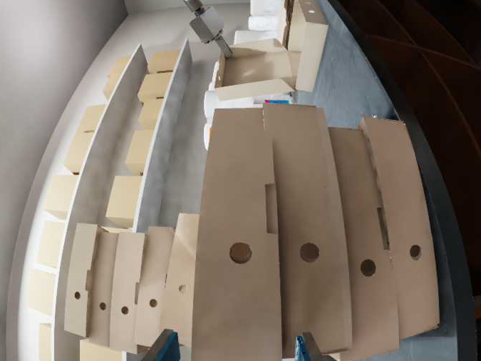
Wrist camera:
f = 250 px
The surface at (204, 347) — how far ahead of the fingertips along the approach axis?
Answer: around 0.7 centimetres
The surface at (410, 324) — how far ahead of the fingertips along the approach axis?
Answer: around 4.6 centimetres
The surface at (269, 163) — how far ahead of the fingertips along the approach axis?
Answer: around 7.9 centimetres
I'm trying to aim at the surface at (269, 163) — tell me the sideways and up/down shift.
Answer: right 2.4 centimetres; up 12.5 centimetres
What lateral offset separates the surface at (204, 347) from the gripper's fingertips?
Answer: left 2.2 centimetres
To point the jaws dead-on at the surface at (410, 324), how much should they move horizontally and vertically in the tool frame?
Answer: right 15.7 centimetres; down 2.9 centimetres
